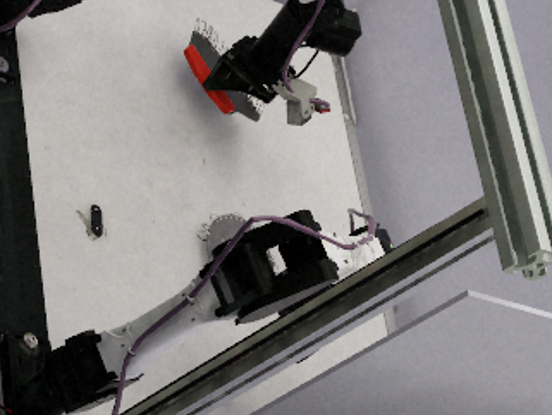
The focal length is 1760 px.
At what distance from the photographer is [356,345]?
109.77 inches

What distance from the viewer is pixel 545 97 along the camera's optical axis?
2.777 m

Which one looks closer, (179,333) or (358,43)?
(179,333)

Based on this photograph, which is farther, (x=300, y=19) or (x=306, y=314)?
(x=300, y=19)

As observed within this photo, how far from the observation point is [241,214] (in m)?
2.740

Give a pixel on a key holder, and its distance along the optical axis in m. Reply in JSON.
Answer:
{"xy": [196, 52], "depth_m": 2.745}

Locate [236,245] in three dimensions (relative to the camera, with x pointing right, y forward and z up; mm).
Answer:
(-46, 2042, -44)

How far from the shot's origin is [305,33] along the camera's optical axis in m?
2.581

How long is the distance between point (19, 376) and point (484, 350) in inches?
36.25

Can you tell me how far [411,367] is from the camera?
4.863 feet

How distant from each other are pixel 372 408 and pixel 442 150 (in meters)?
1.404

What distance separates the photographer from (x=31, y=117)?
98.86 inches

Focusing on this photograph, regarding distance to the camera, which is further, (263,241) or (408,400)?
(263,241)

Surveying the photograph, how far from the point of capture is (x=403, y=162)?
297.8 centimetres

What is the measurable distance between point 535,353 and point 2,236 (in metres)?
1.043

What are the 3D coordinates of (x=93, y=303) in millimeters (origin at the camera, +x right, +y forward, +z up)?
(-252, 2423, -133)

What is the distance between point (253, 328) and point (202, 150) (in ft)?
0.992

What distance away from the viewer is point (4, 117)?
246.7 centimetres
